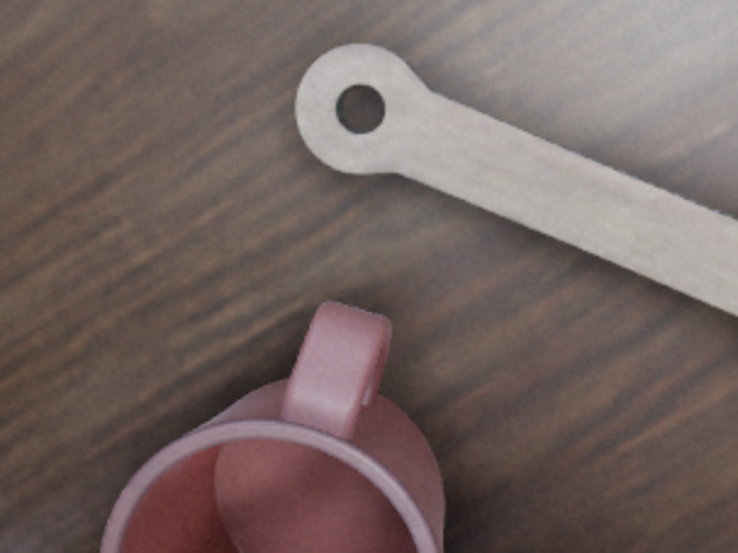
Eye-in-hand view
I'm checking: the wooden slotted spatula at (x=532, y=176) further than 0.1 metres from the camera? (yes/no)
=> yes
How far is the spot at (x=502, y=35) from where the picture was taken in meters?
=> 0.195 metres
Can you tell if the spot at (x=736, y=113) is more than 0.1 metres away from the camera? (yes/no)
=> yes
The spot at (x=729, y=347): less than 0.3 metres from camera? (yes/no)
=> yes
Compute the depth of the spot at (x=103, y=98) in camera coordinates. In meters, please.
=> 0.214 metres
